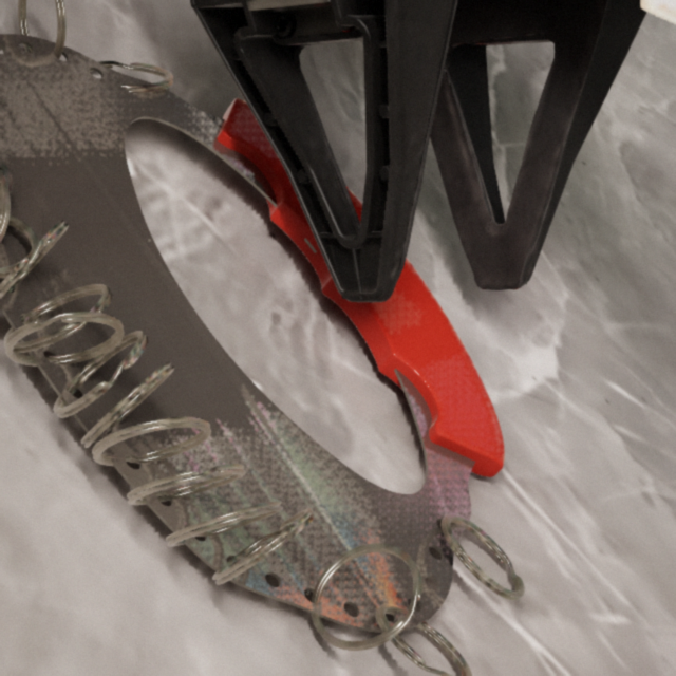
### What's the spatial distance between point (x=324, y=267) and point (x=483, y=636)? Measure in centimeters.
10.3 centimeters

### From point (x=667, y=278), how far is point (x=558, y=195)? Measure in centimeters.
10.0 centimeters

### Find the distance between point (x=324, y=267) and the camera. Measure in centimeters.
58.0 centimeters

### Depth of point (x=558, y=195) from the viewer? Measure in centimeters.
58.6 centimeters

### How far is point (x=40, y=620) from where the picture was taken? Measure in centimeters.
46.5 centimeters

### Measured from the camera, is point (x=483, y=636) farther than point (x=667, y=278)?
no

